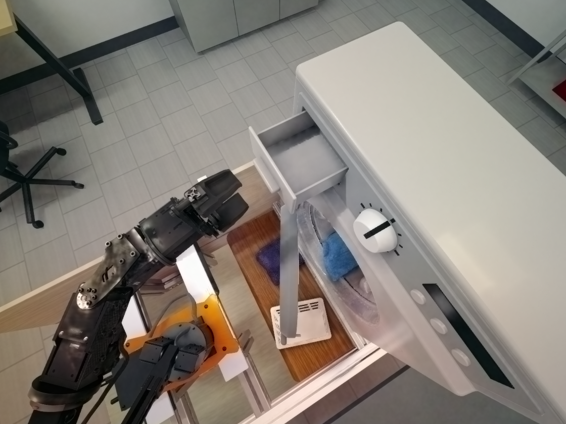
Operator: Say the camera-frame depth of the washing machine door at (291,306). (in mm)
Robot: 311 mm
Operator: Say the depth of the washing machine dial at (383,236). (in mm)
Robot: 218 mm
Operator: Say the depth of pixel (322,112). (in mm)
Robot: 238 mm
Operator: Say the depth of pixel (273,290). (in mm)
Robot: 618 mm
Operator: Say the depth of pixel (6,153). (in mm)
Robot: 1219 mm
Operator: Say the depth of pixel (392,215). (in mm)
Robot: 210 mm
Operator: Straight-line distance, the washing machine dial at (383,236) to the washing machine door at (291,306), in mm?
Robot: 167 mm
